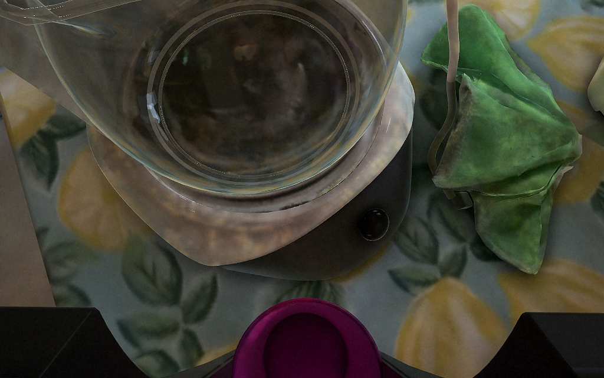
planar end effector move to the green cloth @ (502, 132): right: 10.3 cm / up: 6.8 cm
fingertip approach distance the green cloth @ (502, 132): 8.6 cm
